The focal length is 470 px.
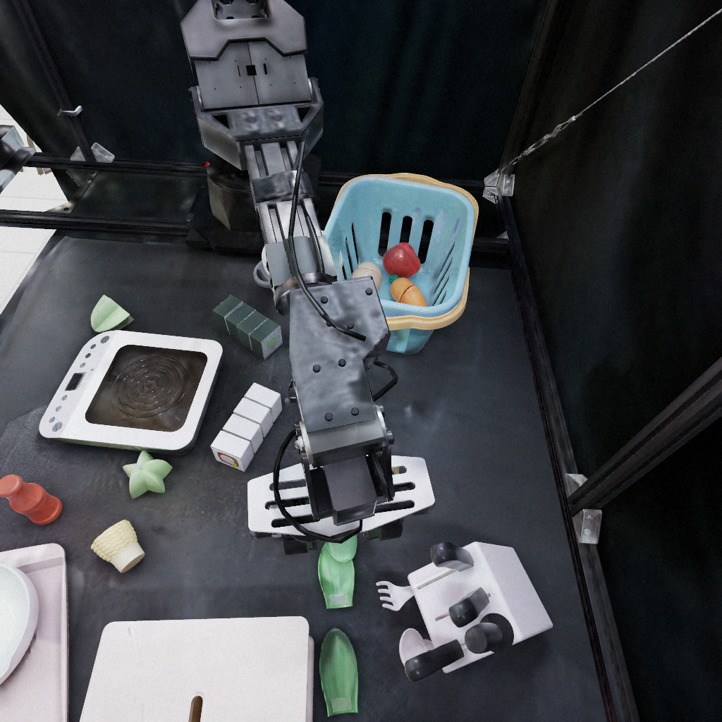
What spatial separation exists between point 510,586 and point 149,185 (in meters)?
0.849

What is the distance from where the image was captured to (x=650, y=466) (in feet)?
1.297

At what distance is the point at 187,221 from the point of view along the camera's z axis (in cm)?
73.9

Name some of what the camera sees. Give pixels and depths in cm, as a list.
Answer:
- husk leaf (333, 665): 42.4 cm
- black handled knife (480, 600): 32.6 cm
- red ketchup bottle (22, 503): 45.0 cm

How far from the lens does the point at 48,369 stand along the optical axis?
603 millimetres

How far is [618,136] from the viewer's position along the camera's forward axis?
49.5 cm

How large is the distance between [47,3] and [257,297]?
524 millimetres

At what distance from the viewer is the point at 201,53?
0.365 meters

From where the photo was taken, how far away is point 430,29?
2.218 ft

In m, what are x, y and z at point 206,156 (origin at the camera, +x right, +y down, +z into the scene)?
(-0.288, -0.383, 0.879)

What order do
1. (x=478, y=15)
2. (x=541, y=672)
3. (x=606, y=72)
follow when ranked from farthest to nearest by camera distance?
1. (x=478, y=15)
2. (x=606, y=72)
3. (x=541, y=672)

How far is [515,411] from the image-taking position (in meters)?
0.595

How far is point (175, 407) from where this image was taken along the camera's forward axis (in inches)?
21.26

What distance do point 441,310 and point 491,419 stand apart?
163 mm

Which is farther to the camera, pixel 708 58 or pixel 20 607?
pixel 20 607

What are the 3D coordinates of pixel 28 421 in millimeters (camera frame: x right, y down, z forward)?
(-394, 71, 558)

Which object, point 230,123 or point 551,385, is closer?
point 230,123

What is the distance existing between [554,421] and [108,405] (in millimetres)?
522
